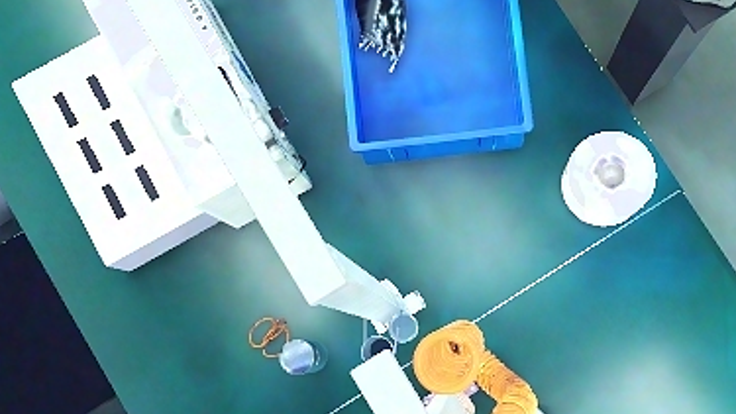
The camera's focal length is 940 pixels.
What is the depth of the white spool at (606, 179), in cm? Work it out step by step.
True size ≈ 19.5 cm
Edge pixels: (573, 213), (641, 145)
Size in the image = √((641 − 573)² + (213 − 145)²) = 96 px
Distance = focal length × true size / size in the image = 940 × 19.5 / 96 = 190.9 cm
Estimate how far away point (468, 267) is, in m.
1.848
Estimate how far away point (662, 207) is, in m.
1.851
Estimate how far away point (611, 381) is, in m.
1.816
